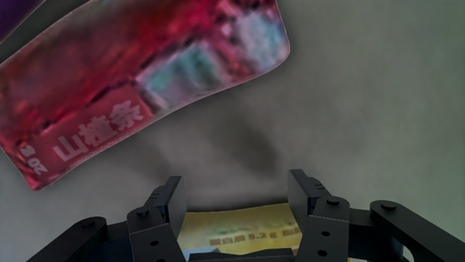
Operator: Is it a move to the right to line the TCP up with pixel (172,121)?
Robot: no
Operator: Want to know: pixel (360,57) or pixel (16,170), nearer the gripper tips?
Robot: pixel (360,57)
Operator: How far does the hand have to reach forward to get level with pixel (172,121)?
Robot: 1.1 centimetres
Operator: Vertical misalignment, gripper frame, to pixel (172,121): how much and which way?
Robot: up: 3.6 centimetres
